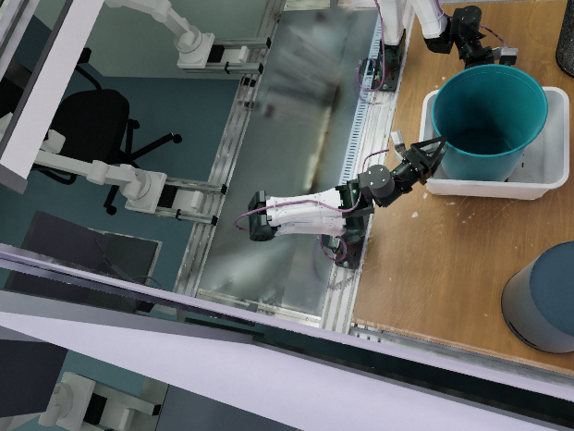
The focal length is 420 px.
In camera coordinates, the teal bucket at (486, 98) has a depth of 111.6 centimeters.
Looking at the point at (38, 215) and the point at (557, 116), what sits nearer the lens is the point at (38, 215).
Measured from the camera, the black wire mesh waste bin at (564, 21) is 114.0 centimeters away.
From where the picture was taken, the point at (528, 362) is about 104.2 centimeters away.
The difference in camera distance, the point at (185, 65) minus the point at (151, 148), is -87.0 centimeters.
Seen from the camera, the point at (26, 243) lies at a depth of 74.9 centimeters.
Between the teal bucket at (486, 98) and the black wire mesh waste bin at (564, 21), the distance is 30.8 centimeters.
